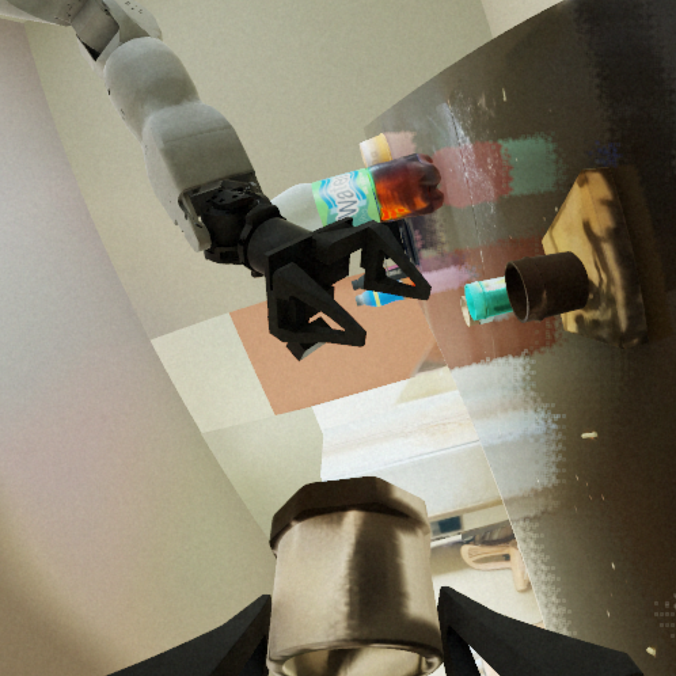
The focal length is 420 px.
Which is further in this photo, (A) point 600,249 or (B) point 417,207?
(B) point 417,207

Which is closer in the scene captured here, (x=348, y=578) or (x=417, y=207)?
(x=348, y=578)

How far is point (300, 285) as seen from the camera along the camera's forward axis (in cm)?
29.8

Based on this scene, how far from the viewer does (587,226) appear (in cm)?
16.7

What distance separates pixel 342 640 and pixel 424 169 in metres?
0.519

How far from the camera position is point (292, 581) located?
10.6 cm

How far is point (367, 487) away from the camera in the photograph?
0.127 meters

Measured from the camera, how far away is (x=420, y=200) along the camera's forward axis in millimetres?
514

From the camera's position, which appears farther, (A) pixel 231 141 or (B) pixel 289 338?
(A) pixel 231 141

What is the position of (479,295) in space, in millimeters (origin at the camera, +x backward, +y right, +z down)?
(-343, 121, -39)

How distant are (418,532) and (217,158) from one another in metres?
0.411

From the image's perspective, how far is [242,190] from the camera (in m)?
0.437

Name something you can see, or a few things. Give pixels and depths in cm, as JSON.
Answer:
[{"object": "pipe fitting", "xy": [356, 547], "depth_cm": 10.9}, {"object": "wooden block", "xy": [603, 259], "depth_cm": 16.0}, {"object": "dark open cylinder", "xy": [561, 272], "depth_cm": 18.0}]

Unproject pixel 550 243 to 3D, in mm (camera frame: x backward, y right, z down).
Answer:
(-215, 121, -57)

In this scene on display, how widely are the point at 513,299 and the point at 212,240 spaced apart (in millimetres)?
312

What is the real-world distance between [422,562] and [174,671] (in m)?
0.083

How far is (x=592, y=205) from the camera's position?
0.514 ft

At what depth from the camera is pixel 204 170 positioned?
397mm
